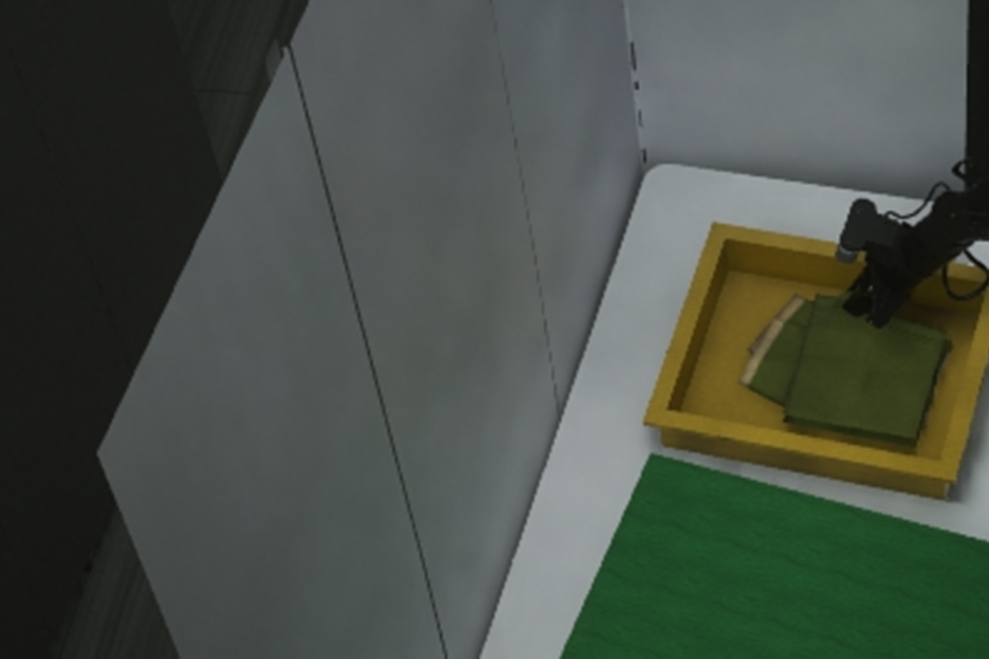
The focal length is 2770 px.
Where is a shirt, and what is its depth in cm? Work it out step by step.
Pixel: (813, 359)
Endpoints: (758, 336), (933, 396)
Span in the image = √((933 - 758)² + (396 - 336)²) = 185 px
Actual span ≈ 22.5 cm
Depth = focal length · actual span / span in the image = 2770 · 22.5 / 185 = 336.9 cm
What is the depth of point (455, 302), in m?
2.780
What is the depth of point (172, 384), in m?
2.106
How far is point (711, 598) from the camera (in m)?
3.002
